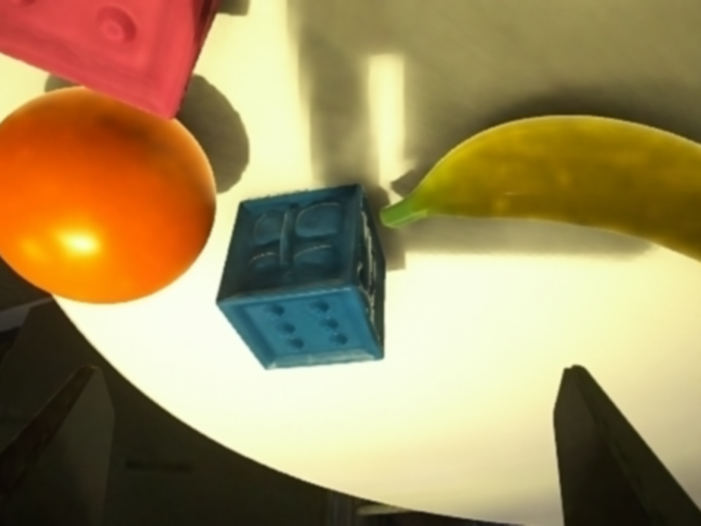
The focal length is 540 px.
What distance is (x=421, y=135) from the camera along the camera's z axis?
0.203m

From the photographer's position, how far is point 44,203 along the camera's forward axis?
152 mm

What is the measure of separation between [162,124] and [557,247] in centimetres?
17.8

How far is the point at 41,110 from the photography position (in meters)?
0.159

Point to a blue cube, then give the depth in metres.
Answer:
(314,246), 0.211 metres

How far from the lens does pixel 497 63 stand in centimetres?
17.8

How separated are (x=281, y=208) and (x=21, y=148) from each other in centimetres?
9.9

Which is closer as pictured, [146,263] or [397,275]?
[146,263]

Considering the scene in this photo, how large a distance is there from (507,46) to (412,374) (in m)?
0.234

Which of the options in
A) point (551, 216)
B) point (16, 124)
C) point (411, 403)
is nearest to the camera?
point (16, 124)

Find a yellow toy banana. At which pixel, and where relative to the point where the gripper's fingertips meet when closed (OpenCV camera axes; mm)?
(698, 206), offset (117, -40, 86)

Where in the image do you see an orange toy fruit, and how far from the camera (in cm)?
(92, 224), 15.5 cm

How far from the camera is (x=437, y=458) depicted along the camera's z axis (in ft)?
1.586

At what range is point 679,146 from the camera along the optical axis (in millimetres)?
174

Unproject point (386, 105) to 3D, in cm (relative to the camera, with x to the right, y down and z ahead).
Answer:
(1.3, -5.6, 19.4)

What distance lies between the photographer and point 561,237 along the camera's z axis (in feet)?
0.802

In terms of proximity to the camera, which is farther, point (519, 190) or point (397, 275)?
point (397, 275)

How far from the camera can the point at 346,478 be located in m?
0.543

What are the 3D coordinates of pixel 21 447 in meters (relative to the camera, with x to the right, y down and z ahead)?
(-0.043, 0.024, 0.072)

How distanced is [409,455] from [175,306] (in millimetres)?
274
